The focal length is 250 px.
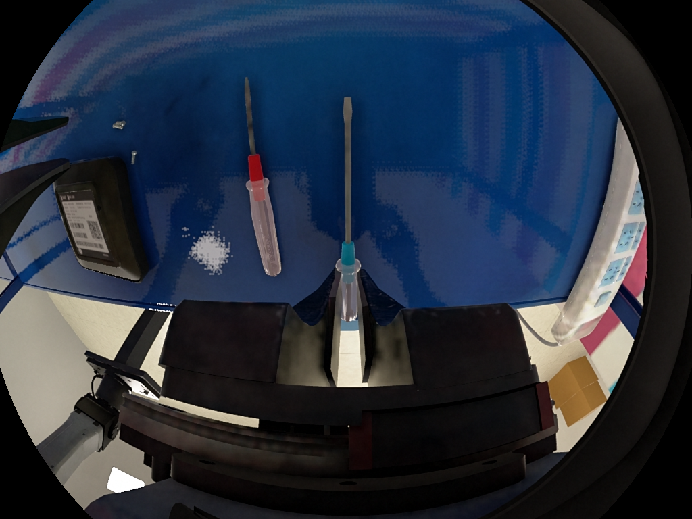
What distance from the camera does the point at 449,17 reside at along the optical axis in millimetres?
84

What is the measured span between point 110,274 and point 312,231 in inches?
8.27

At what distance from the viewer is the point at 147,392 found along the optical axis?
0.301 m

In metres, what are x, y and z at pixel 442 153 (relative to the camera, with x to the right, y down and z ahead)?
(0.058, -0.064, 0.133)

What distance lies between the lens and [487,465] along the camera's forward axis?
0.021 m

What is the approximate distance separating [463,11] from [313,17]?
8.6 centimetres

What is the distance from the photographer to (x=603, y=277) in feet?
0.509

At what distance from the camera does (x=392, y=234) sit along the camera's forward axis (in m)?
0.165

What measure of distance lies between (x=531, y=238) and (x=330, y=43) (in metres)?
0.200

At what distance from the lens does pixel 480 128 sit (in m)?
0.122

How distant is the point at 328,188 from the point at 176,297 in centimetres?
17.9

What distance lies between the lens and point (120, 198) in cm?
12.6

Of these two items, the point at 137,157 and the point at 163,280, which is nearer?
the point at 137,157

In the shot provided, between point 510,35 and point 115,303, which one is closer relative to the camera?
point 510,35

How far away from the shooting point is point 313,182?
14.5 centimetres

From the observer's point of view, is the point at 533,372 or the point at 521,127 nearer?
the point at 533,372

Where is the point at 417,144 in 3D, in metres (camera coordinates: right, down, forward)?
(0.041, -0.067, 0.131)
